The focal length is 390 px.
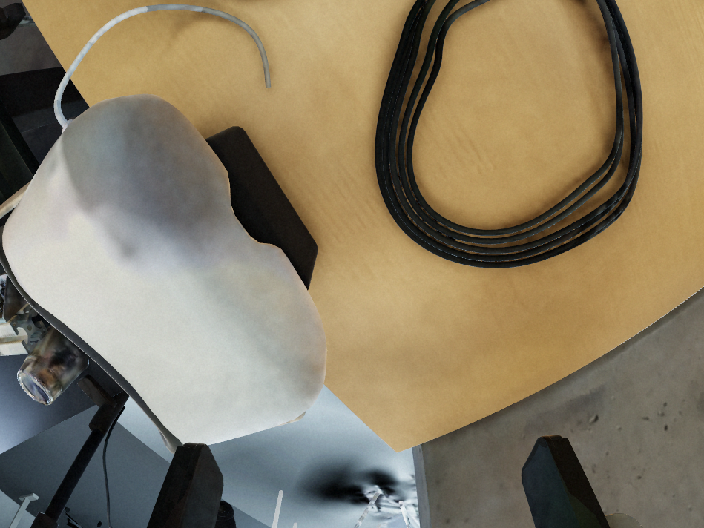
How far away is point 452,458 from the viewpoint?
0.36 metres

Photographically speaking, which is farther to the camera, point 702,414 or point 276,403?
point 702,414

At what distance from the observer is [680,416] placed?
0.23 meters

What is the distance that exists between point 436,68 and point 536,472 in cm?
21.5

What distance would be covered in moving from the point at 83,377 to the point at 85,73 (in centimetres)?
33.7

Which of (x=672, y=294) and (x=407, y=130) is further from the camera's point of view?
(x=672, y=294)

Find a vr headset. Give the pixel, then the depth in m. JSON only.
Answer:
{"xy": [231, 311], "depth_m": 0.139}

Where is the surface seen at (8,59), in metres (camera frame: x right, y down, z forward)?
(-1.203, -0.707, 0.853)

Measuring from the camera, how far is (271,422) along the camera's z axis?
0.555 ft

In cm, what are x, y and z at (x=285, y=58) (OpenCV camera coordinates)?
(-4.3, -13.2, 22.6)

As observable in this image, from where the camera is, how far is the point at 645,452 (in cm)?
23.5

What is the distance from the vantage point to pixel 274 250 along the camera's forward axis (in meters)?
0.20

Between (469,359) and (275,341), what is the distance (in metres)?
0.23

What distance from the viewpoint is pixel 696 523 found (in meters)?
0.16

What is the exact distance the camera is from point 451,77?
0.23 metres

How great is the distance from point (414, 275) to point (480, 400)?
165mm

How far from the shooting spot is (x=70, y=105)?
48.1cm

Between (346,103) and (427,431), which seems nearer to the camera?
(346,103)
